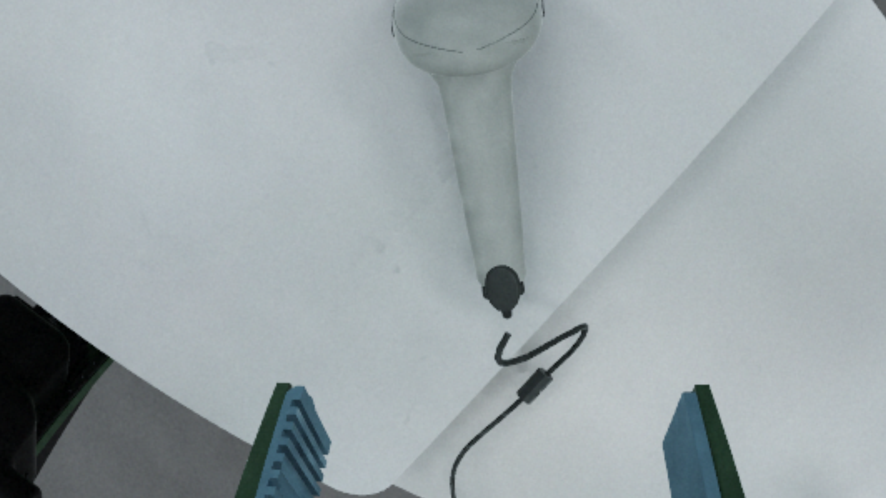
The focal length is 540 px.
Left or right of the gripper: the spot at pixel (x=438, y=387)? Left.
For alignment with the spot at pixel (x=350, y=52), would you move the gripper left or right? Left.
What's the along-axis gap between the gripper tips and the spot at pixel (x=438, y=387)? 0.161 metres.
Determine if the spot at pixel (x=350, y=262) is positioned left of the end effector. Yes.
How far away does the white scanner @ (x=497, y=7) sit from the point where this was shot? 0.204 metres.
